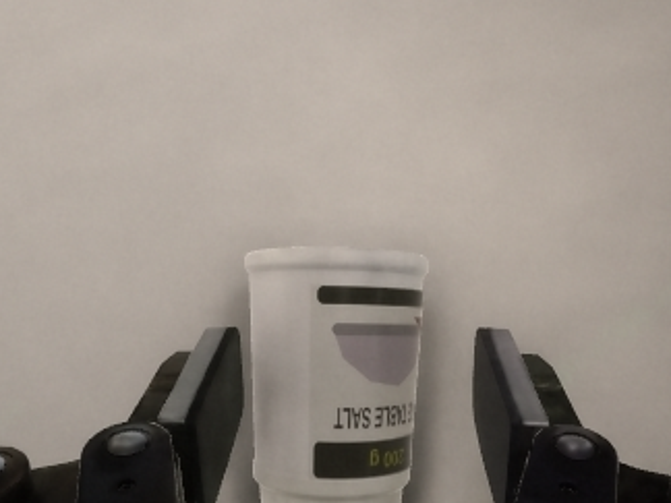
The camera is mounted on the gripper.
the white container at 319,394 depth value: 13.5 centimeters
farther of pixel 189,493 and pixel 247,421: pixel 247,421
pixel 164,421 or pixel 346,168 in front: pixel 164,421
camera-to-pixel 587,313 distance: 17.6 centimeters
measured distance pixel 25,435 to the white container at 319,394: 8.9 centimeters
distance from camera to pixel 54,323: 17.8 centimeters
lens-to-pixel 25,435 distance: 17.3 centimeters
